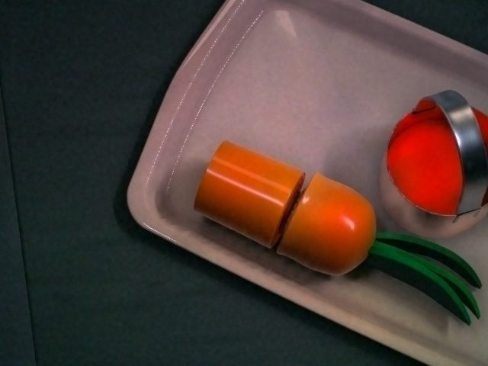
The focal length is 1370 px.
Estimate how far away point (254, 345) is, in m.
0.623
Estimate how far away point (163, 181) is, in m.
0.643
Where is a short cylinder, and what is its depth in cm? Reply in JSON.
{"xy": [444, 102], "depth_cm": 58.6}
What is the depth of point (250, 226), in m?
0.608
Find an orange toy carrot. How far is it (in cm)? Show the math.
Location: (348, 239)
Edge pixels: (292, 210), (471, 293)
Apparent size = √((471 - 292)² + (293 - 210)²) = 197 px
True size ≈ 8.9 cm
Distance from the camera = focal length × true size / apparent size = 1370 × 8.9 / 197 = 61.9 cm
